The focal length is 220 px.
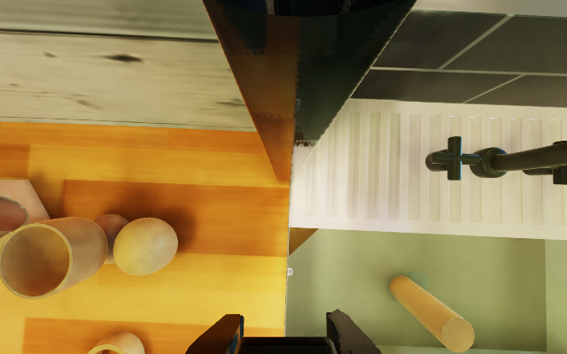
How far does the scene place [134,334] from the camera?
0.184 metres

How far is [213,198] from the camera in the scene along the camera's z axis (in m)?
0.189

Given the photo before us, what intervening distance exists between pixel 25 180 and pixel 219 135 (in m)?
0.171

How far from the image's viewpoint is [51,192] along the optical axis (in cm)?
18.9

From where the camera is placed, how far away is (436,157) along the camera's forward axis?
0.541 feet

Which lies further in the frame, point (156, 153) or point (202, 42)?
point (156, 153)

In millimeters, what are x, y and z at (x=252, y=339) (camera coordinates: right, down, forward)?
(-9, 47, 62)

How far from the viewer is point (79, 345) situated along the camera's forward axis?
0.183 metres

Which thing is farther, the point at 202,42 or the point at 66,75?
the point at 66,75

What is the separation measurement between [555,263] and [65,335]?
1.744 feet

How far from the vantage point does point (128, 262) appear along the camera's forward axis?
0.145m

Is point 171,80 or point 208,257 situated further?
point 208,257

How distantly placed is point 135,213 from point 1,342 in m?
0.155

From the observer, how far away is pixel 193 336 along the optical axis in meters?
0.184

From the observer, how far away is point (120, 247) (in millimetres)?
147

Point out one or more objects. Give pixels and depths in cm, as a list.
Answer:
- tall wooden cylinder (454,328): 18.7 cm
- wooden ball (147,252): 14.8 cm

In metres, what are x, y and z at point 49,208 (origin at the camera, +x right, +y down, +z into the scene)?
(-0.205, 0.028, 0.189)

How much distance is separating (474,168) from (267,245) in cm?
19.0
